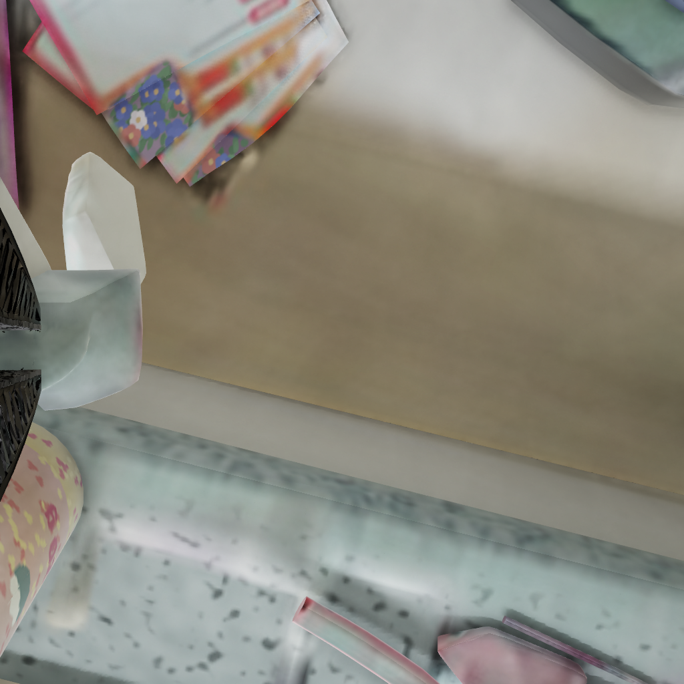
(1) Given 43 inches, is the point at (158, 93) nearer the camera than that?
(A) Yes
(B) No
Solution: (A)
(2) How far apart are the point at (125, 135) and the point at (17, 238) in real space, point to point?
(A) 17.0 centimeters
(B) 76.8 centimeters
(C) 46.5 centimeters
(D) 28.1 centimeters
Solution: (D)
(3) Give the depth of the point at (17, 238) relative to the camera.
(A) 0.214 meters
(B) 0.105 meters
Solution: (A)
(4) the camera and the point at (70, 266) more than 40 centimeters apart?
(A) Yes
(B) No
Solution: (B)
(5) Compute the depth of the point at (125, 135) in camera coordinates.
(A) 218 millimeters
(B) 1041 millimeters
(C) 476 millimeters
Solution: (C)
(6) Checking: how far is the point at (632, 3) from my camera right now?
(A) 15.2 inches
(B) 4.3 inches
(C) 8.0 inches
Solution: (A)
